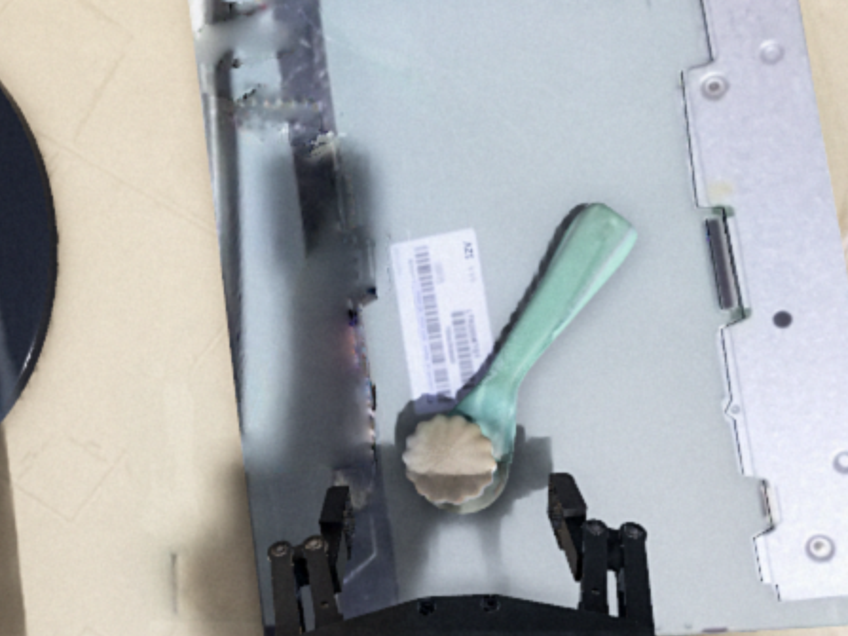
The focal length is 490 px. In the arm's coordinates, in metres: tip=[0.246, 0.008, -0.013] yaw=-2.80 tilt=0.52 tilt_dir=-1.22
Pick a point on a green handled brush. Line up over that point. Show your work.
Green handled brush: pixel (469, 460)
Going straight down, the gripper lands at: (447, 492)
Error right in the image ≈ 0.008 m
Error up in the image ≈ 0.012 m
Image right, in the arm's axes = (cos(yaw), sin(yaw)) = (cos(-2.80), sin(-2.80)) = (-0.942, -0.335)
Image up, in the arm's axes = (-sin(yaw), cos(yaw)) = (0.335, -0.942)
Move = error right × image right + error up × image up = 0.008 × (-0.942, -0.335) + 0.012 × (0.335, -0.942) = (-0.004, -0.014) m
Target = tip + move = (0.246, 0.008) + (-0.004, -0.014) = (0.242, -0.006) m
Length of the move = √((-0.004)² + (-0.014)²) = 0.015 m
Lined up before the move (within 0.02 m)? 0.015 < 0.02, so yes
